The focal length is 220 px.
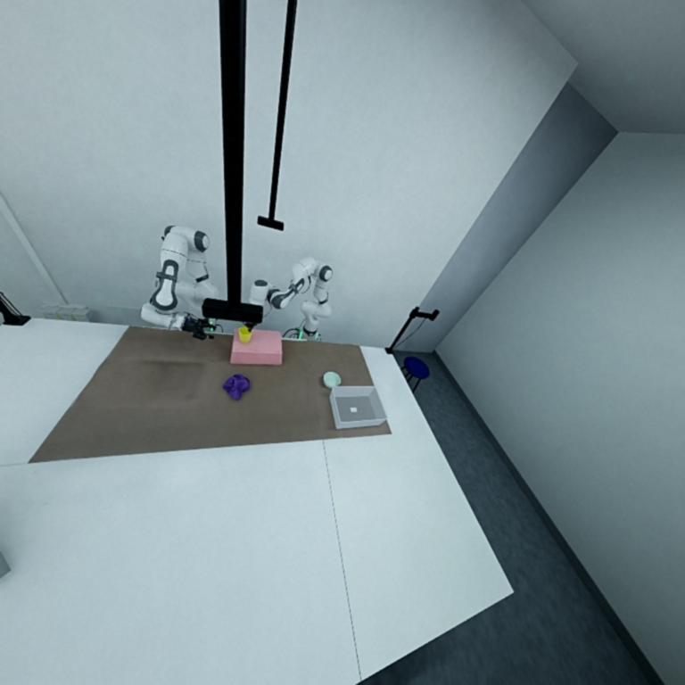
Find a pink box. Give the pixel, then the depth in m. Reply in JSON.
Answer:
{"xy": [268, 353], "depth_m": 1.400}

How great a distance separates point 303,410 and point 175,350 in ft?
2.844

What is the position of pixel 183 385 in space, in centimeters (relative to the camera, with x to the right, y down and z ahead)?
(-86.9, 23.6, 117.8)

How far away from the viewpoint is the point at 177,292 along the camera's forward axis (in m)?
1.353

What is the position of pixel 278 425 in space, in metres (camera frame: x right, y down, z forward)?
(-0.350, 0.458, 1.185)

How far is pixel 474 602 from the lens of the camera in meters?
0.915

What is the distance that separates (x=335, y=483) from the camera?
3.516ft

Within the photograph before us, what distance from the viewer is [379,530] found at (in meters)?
0.992

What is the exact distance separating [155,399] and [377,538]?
49.39 inches

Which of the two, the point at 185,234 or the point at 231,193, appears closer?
the point at 231,193

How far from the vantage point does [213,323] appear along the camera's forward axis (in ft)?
5.599

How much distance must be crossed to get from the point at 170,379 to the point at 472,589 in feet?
5.775

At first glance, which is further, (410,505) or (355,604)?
(410,505)

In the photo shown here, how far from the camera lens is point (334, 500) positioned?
1.019m

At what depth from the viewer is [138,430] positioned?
0.973 metres

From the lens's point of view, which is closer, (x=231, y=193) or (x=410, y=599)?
(x=231, y=193)

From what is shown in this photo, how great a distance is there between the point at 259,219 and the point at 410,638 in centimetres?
165.3

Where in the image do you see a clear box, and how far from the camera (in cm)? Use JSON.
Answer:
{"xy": [349, 408], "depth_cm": 140.4}

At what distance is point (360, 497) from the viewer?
1064 millimetres
